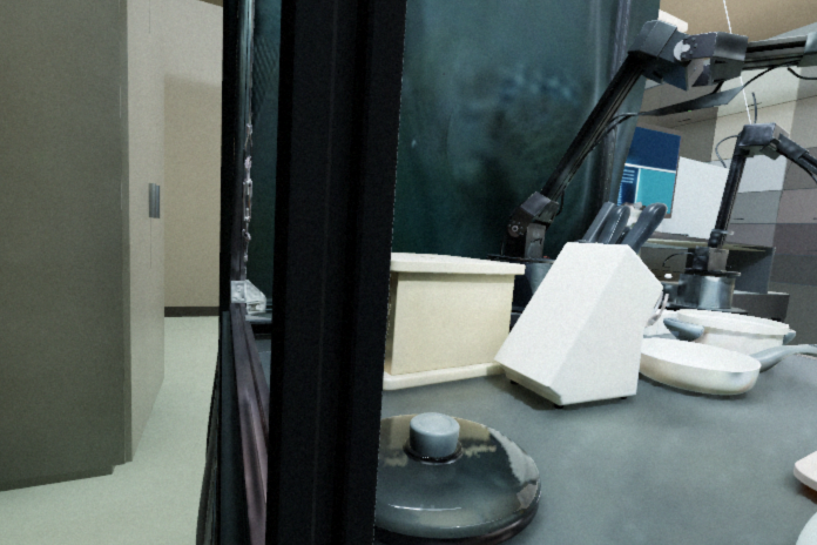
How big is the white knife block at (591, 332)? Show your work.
Actual size ≈ 14.1 cm
Endpoints: (549, 400), (639, 257)
Size in pixels = √((639 − 549)² + (400 − 257)²) = 169 px
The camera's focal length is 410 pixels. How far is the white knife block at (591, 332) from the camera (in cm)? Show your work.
Distance from the camera = focal length × actual size / size in pixels = 410 × 14.1 / 169 = 34.2 cm
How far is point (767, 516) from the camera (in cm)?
21.2
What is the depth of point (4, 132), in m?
1.19
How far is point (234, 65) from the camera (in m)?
0.60
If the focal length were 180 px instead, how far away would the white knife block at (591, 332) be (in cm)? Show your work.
Distance from the camera = focal length × actual size / size in pixels = 180 × 14.1 / 169 = 15.0 cm
